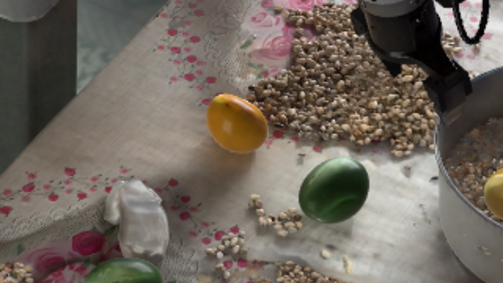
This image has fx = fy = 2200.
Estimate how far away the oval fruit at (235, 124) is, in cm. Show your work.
Real span ≈ 6.9 cm
Edges: (207, 110), (265, 139)
Span in the image = √((265 − 207)² + (139 − 110)²) = 65 px
Distance = focal length × real span / span in the image = 2200 × 6.9 / 65 = 233.5 cm
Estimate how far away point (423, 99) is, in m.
2.438
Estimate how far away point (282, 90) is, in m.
2.435
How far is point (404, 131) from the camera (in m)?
2.420
